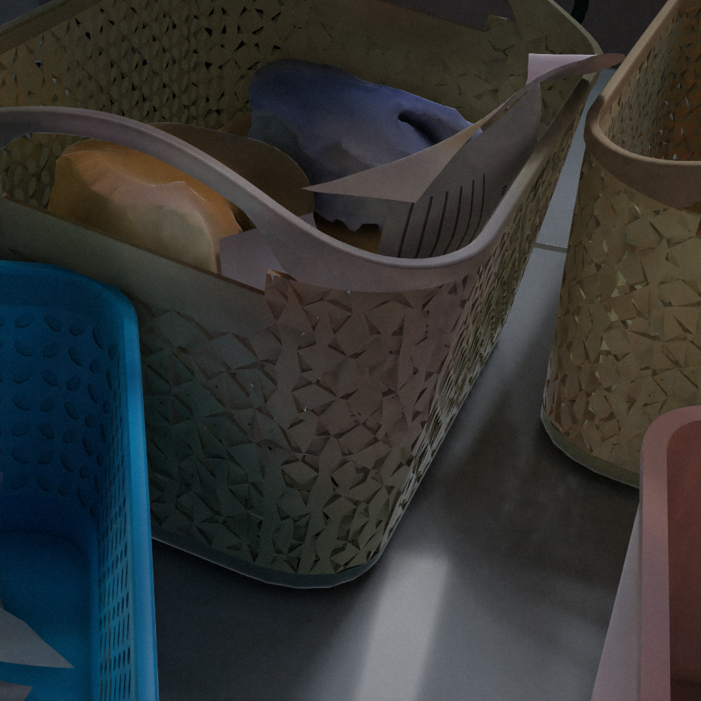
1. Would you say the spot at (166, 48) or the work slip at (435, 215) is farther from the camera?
The spot at (166, 48).
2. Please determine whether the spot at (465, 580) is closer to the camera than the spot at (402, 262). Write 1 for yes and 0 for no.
0
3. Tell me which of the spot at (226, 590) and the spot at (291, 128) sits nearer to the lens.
The spot at (226, 590).
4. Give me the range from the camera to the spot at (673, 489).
0.24 m.
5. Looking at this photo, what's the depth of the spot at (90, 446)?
0.26 m.
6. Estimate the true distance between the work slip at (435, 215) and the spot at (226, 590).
0.09 m.
